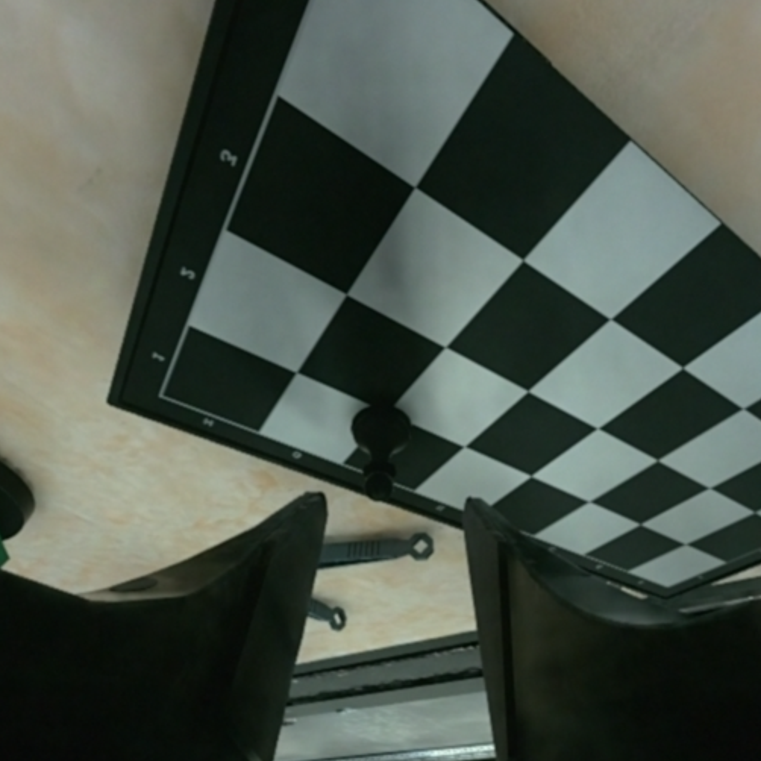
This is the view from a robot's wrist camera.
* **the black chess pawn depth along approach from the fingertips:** 22 mm
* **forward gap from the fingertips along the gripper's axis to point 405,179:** 27 mm
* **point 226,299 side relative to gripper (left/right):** left
